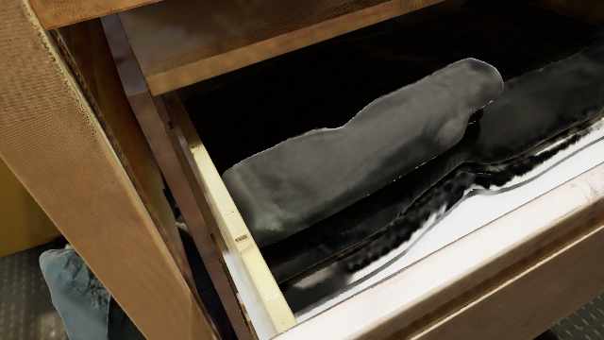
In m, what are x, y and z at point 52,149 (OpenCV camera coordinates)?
(-0.175, -0.014, 0.286)

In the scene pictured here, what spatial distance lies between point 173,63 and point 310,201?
0.17 metres

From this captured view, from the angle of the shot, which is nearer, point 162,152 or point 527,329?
point 527,329

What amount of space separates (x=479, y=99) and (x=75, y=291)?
0.85 m

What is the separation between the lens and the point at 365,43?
620 millimetres

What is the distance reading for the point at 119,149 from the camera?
0.36m

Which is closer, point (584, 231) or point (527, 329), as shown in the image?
point (584, 231)

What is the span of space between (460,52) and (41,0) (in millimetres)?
525

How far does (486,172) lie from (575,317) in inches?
26.66

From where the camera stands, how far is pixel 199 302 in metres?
0.52

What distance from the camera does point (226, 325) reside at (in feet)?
3.25

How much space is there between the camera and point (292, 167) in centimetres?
37.3

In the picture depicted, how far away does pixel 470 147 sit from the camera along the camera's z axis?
453mm

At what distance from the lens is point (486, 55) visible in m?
0.57

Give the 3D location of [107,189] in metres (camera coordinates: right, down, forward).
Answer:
(-0.155, 0.015, 0.323)

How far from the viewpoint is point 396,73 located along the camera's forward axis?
54.4 cm

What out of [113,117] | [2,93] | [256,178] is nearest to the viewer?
[2,93]

